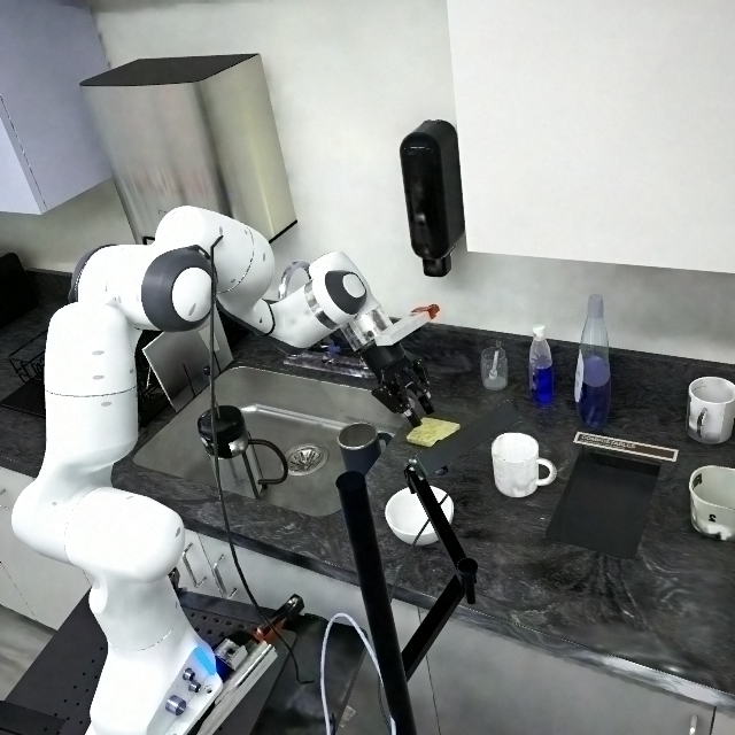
Query: Along the optical axis, what's the offset from the white mug at x=508, y=473 to the base door at x=14, y=597? Answer in m. A rough figure will do. Answer in JSON.
Result: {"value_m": 0.9}
Query: How far is it from the spot at pixel x=248, y=284 over to the base door at x=14, y=597? Answer in m. A rough figure will do. Answer in JSON.
Result: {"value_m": 1.7}
Query: Range to the dish soap bottle at x=592, y=410? Answer in m. A rough figure will do. Answer in JSON.
Result: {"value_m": 1.4}
Query: How far is it from the white mug at x=508, y=473 over to the spot at pixel x=345, y=157? Answer in m. A rough figure will do. Answer in JSON.
Result: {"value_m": 0.7}
